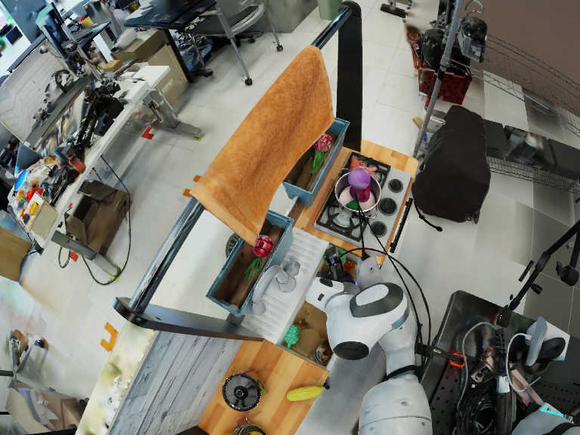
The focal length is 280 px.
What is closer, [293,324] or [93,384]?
[293,324]

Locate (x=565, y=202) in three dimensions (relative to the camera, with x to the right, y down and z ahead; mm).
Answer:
(1856, -99, 1277)

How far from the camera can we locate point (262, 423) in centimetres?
62.0

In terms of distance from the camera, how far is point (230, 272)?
2.191ft

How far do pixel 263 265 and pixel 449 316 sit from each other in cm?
46.8

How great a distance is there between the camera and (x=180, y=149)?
1829 mm

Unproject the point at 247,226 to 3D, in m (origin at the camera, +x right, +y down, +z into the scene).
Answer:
(-0.057, 0.012, 0.376)

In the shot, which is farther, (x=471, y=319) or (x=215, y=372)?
(x=215, y=372)

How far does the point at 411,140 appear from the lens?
1612 millimetres

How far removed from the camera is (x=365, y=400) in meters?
0.350

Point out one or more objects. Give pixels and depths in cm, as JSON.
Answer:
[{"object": "orange towel", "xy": [293, 124], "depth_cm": 42.3}, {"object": "yellow toy", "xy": [302, 395], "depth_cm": 61.5}, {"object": "pan lid", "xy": [237, 387], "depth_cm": 59.7}, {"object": "purple ball", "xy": [360, 183], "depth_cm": 73.7}, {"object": "tap", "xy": [257, 294], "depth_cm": 56.7}, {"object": "red toy", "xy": [260, 248], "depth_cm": 65.5}]

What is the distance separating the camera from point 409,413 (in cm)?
29.2

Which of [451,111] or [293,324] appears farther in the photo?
[451,111]

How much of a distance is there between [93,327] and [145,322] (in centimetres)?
161.0

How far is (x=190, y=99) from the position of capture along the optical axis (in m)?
2.053

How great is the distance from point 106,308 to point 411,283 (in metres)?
1.716

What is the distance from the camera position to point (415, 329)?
53.3 cm

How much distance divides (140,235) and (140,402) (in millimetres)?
1416
